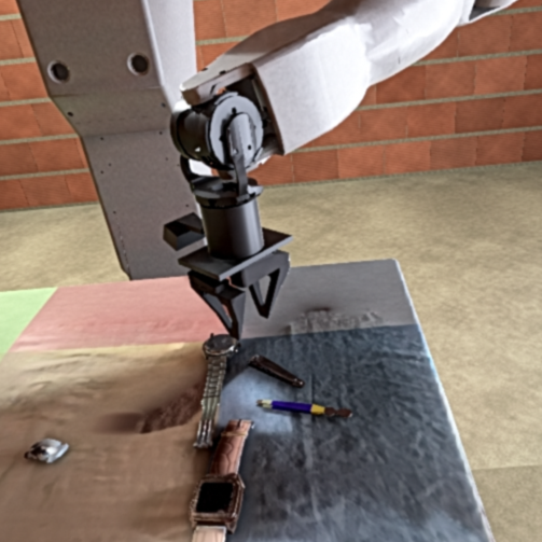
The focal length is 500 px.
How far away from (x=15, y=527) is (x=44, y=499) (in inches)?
1.18

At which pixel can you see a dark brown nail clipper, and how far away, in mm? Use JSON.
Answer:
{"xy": [279, 371], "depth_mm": 568}

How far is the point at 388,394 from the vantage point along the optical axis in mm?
523

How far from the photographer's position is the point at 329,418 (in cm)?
50.6

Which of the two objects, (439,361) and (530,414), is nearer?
(530,414)

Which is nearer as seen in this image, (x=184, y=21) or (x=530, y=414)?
(x=184, y=21)

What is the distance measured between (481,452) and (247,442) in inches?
41.48

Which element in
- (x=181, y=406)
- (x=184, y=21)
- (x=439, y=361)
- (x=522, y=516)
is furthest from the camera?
(x=439, y=361)

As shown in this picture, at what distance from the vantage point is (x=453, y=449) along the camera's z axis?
1.476 feet

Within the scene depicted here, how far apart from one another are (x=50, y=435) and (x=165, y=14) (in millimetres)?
640

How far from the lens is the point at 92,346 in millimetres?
678

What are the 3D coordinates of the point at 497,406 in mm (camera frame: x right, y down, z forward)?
(676, 406, 1432)

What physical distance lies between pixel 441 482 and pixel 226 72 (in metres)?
0.399

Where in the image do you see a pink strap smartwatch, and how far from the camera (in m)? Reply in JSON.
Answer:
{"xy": [217, 500], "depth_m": 0.425}

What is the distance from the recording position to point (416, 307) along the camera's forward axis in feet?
6.328

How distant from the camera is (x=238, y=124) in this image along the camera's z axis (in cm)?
43.2

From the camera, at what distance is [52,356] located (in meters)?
0.670

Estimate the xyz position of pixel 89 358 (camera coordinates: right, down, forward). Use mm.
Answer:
(-230, 112, 655)

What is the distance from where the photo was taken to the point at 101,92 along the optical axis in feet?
2.567
